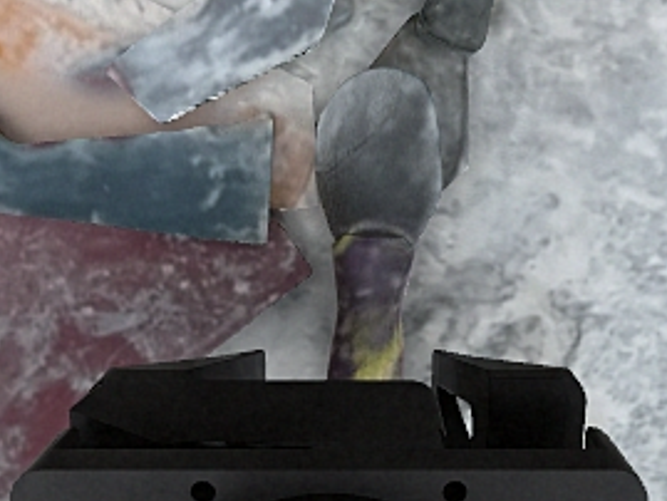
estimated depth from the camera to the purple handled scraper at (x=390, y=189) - 0.251 m
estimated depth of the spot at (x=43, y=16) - 0.257 m
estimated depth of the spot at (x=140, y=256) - 0.265 m
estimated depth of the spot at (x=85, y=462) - 0.101 m
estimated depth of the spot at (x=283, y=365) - 0.281 m
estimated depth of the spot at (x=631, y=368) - 0.271 m
